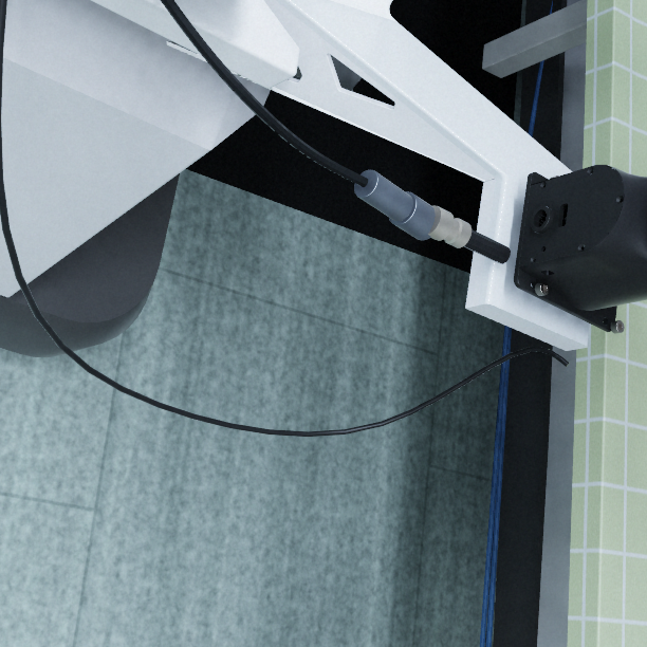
The segment joining the surface at x=215, y=109 and the surface at x=576, y=256 has a length of 1.1 feet.
The distance between the camera and the surface at x=303, y=106 comes out to 5.6 feet.
In camera coordinates, the surface at x=576, y=256 has a depth of 2.4 feet.
A string stretched from the surface at x=368, y=296 to the surface at x=488, y=1 would measure 1.9 feet.
Of the surface at x=604, y=190 and the surface at x=96, y=295, the one nearer the lens is the surface at x=604, y=190.
Of the pair the surface at x=368, y=296 and the surface at x=215, y=109, the one farther out is the surface at x=368, y=296.
Seen from the camera, the surface at x=488, y=1 lies at a depth of 6.5 feet.
The surface at x=604, y=190 and the surface at x=303, y=106 are 3.4 feet apart.
